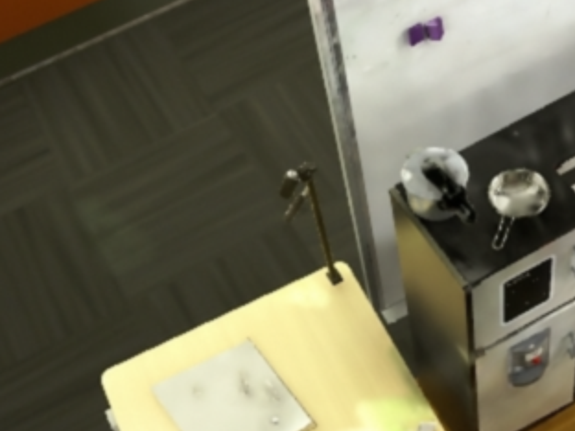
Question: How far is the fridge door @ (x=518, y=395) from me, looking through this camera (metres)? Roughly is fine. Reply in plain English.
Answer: The distance between the lens and the fridge door @ (x=518, y=395) is 2.5 m.

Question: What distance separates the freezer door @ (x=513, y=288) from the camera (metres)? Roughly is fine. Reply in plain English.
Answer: The camera sees the freezer door @ (x=513, y=288) at a depth of 2.1 m.

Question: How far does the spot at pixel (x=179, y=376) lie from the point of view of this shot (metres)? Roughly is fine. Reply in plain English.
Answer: Along the camera's viewing axis, the spot at pixel (x=179, y=376) is 2.6 m out.

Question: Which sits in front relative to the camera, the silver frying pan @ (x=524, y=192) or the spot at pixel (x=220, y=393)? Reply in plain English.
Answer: In the depth comparison of the silver frying pan @ (x=524, y=192) and the spot at pixel (x=220, y=393), the closer one is the silver frying pan @ (x=524, y=192).

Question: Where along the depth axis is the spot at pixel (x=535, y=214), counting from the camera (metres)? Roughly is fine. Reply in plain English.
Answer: The depth of the spot at pixel (x=535, y=214) is 2.1 m.

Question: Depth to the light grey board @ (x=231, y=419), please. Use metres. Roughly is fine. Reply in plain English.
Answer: The camera's distance to the light grey board @ (x=231, y=419) comes out to 2.6 m.

